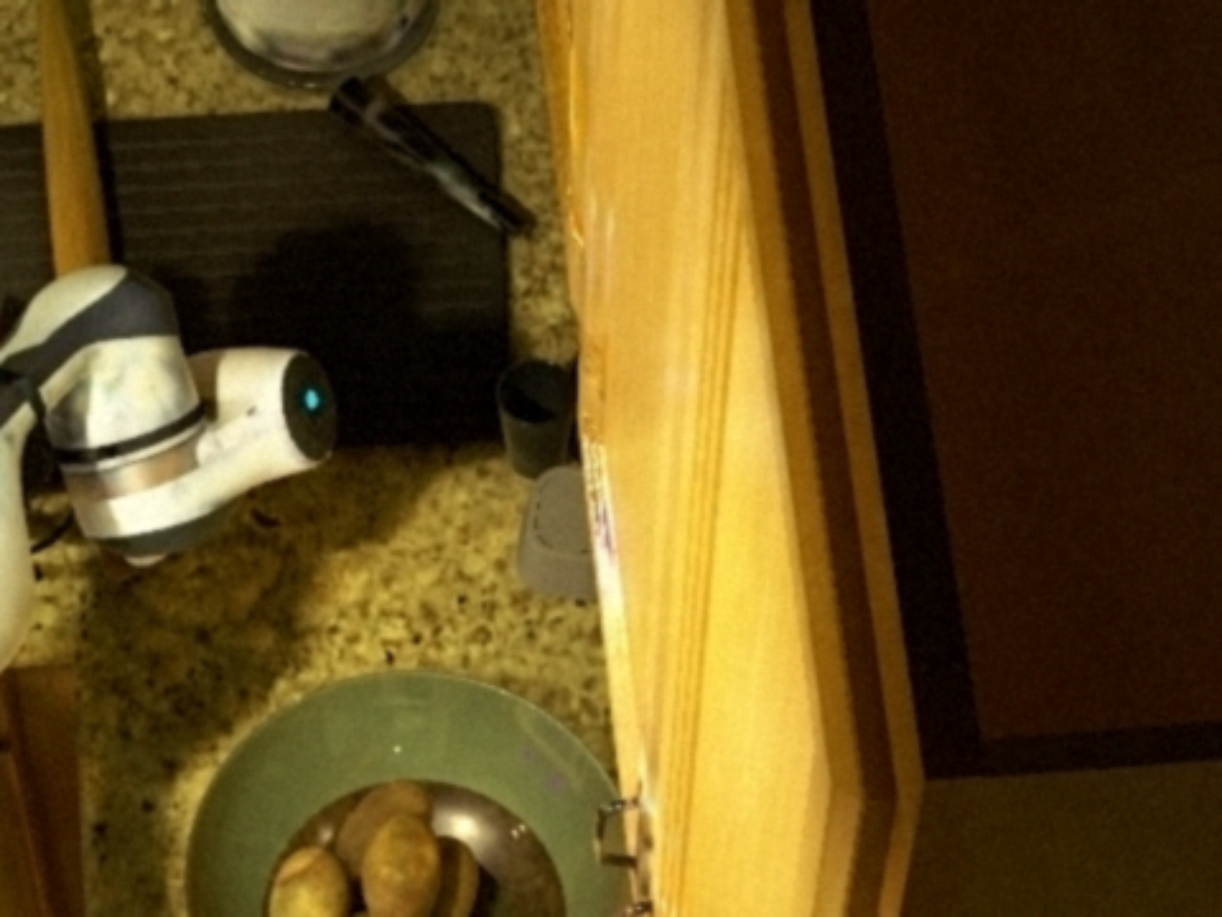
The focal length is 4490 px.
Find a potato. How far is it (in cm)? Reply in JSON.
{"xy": [393, 857], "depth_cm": 291.4}
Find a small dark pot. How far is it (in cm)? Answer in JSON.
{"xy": [533, 449], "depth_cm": 311.3}
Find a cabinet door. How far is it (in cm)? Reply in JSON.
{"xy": [765, 602], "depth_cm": 170.6}
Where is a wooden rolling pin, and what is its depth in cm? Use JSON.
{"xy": [75, 146], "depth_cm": 324.2}
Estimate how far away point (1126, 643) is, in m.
1.80
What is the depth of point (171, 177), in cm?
327.9
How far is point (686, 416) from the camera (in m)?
1.88
